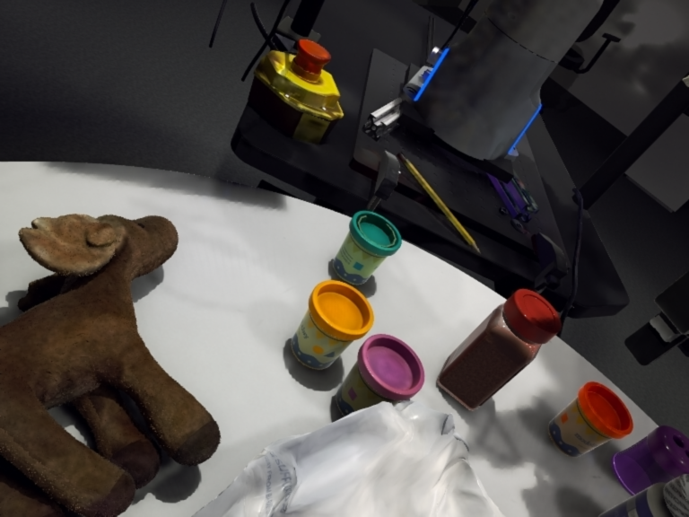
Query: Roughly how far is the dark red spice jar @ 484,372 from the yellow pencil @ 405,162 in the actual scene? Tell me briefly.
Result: Close to 11.6 in.
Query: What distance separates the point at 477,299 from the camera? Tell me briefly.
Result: 23.7 in or so.
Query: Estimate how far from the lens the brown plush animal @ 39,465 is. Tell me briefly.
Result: Roughly 9.9 in from the viewpoint.
